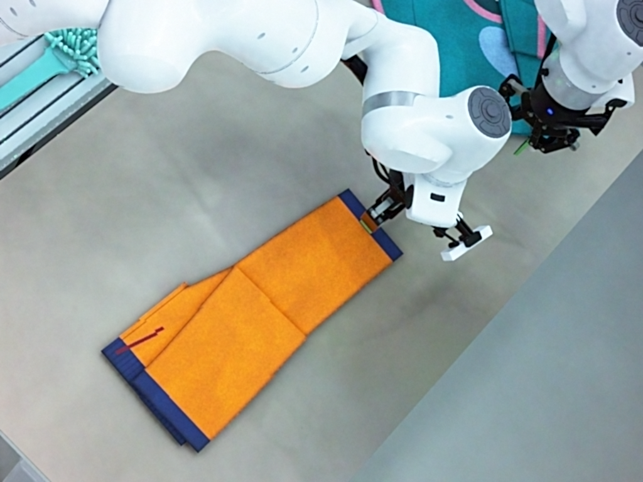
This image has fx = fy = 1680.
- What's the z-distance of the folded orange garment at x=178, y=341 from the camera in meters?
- Looks like 2.19 m.
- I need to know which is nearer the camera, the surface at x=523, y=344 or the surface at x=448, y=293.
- Pretty sure it's the surface at x=448, y=293.
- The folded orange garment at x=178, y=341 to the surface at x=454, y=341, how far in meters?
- Estimated: 0.41 m.
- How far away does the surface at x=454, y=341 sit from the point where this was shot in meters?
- Estimated at 2.37 m.
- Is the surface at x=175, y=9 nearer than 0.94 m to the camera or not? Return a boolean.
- False
